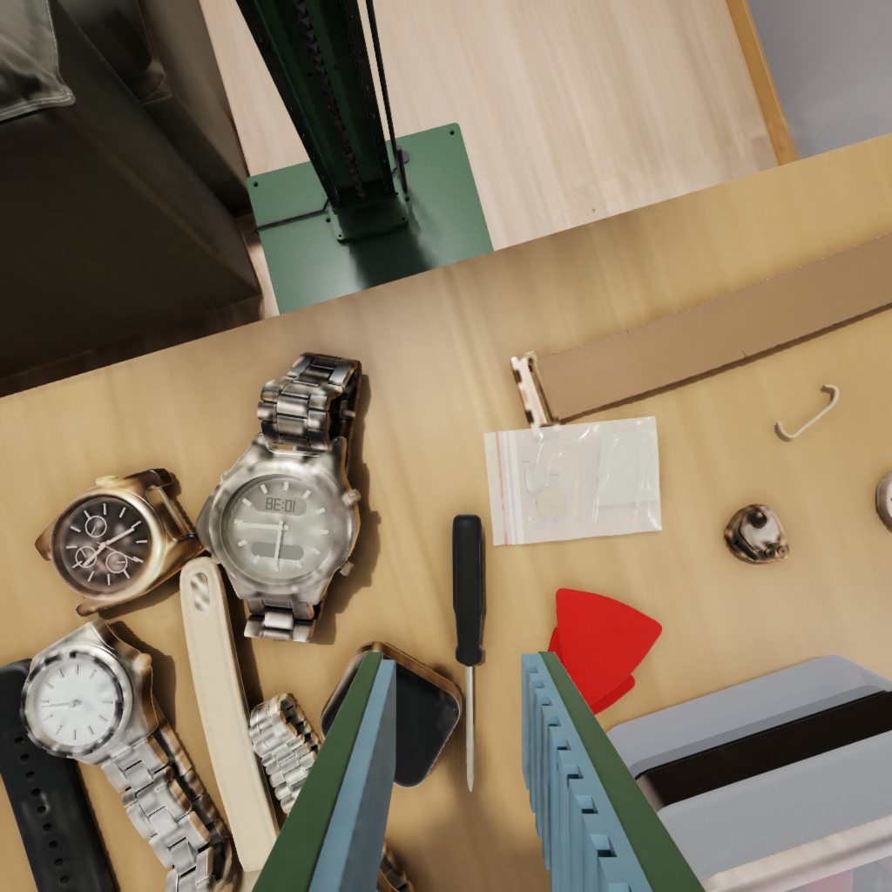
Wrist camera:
### Relative to the gripper's current aim, how far over and up or down is the black handled small screwdriver @ (469,604) (inches)?
Right by 0.2 in / up by 0.2 in

### Relative to the gripper's current aim, how far over and up or down is the small clear zip bag @ (543,483) (inches)?
Right by 1.2 in / up by 1.8 in

### Relative to the gripper's current aim, how far over and up or down is the silver watch @ (93,712) (inches)?
Left by 4.5 in / down by 1.1 in

### Relative to the gripper's current aim, how far over and up or down is the silver digital watch @ (309,518) (inches)?
Left by 1.7 in / up by 1.4 in

### Relative to the gripper's current aim, how far over and up or down is the beige fitness band @ (248,827) (inches)?
Left by 2.7 in / down by 2.8 in

### Relative to the gripper's current aim, how far over and up or down is point (571,417) (inches)?
Right by 1.7 in / up by 2.7 in

### Would the hand remain short of the black handled small screwdriver @ (469,604) following a 1 in forward move along its axis?
Yes

### Need to align with point (555,244): what's my horizontal and vertical correction (inches)?
Right by 1.5 in / up by 5.2 in

